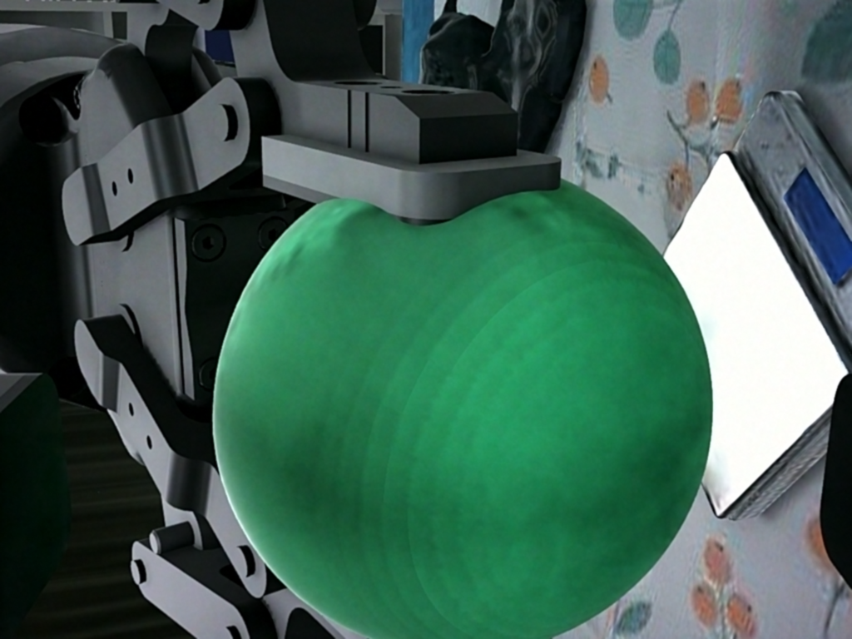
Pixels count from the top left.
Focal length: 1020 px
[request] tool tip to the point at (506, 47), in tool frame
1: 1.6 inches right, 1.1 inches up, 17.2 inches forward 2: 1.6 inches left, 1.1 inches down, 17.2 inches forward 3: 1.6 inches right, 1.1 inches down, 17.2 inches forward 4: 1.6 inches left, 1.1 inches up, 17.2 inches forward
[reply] 1
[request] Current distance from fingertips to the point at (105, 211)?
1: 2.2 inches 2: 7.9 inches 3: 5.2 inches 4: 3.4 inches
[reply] 4
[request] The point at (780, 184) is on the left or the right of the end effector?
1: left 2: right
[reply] 2
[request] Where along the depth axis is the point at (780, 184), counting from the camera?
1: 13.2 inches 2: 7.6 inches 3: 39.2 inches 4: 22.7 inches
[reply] 1
